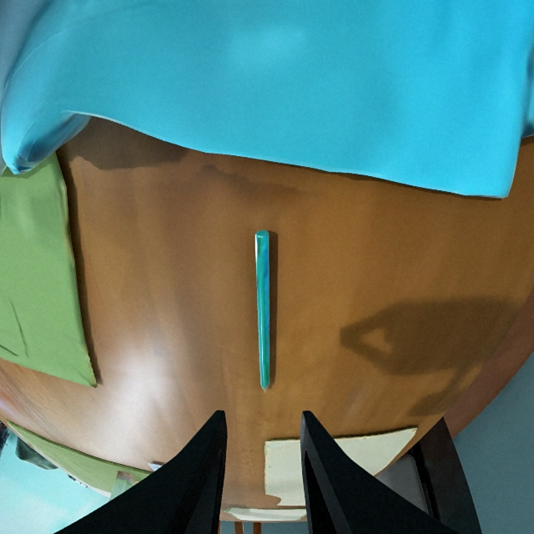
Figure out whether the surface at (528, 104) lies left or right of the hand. right
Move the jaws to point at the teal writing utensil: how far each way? right by 0.1 centimetres, up by 2.7 centimetres
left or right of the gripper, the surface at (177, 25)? left
